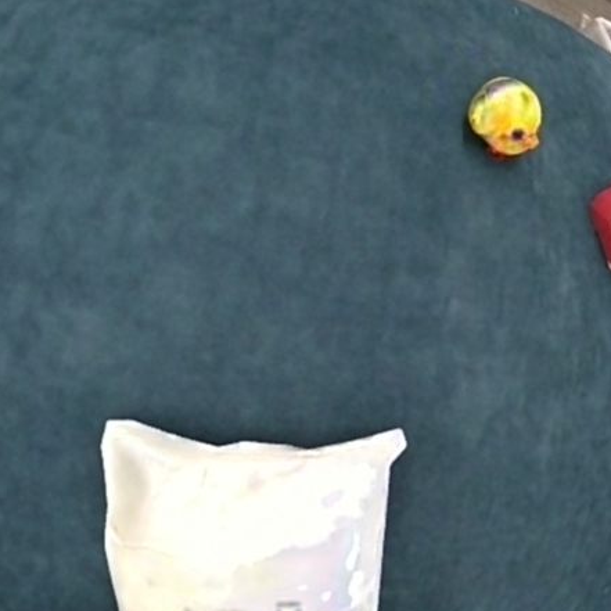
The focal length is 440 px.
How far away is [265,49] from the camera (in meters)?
0.191

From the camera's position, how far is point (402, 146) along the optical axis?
7.55 inches

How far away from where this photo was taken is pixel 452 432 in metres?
0.172

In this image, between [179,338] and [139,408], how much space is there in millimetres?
31

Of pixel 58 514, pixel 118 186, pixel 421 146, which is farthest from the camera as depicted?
pixel 421 146

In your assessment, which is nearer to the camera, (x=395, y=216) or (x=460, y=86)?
(x=395, y=216)

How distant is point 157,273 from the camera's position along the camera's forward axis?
0.164 m

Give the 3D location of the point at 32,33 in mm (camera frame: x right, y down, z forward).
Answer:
(-141, -153, 175)

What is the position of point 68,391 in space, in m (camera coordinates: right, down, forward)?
(-0.091, 0.033, 0.150)

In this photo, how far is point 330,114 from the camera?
0.620 feet

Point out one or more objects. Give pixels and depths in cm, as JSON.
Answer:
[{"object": "small yellow chick toy", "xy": [514, 111], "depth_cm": 17.0}]

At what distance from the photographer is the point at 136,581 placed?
0.106 meters

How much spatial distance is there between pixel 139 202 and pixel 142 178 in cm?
1.2

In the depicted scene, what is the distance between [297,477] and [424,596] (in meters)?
0.093

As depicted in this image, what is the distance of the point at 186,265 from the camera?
166 mm

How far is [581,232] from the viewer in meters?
0.203

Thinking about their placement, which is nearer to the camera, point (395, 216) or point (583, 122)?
point (395, 216)

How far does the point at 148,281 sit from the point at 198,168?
5.3 cm
